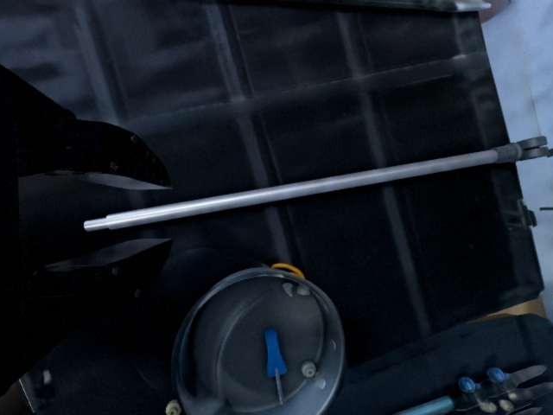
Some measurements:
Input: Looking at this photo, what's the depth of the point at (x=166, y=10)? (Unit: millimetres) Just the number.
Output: 254
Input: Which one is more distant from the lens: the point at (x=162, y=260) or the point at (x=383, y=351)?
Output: point at (x=383, y=351)
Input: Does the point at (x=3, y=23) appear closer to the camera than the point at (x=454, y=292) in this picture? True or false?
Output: true
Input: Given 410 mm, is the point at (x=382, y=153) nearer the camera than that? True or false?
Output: true
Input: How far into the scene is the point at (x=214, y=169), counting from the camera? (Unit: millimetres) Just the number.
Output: 264
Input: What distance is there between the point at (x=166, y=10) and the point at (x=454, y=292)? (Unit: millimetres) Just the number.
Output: 426
